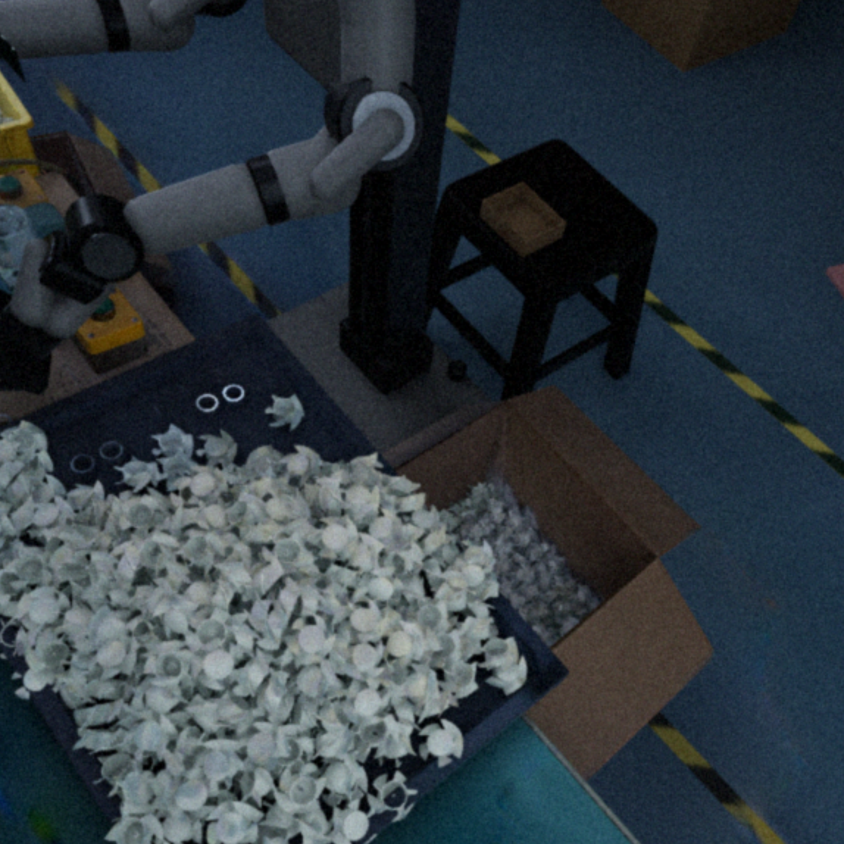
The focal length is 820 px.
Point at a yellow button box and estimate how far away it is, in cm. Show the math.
Pixel: (124, 346)
Edge pixels: (83, 357), (138, 316)
Size in pixels = √((138 − 83)² + (357 − 316)²) = 69 px
True size ≈ 8.1 cm
Depth = focal length × true size / size in pixels = 820 × 8.1 / 69 = 96.3 cm
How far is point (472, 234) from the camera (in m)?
1.639
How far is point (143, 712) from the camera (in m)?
0.717
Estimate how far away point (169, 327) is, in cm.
102.0
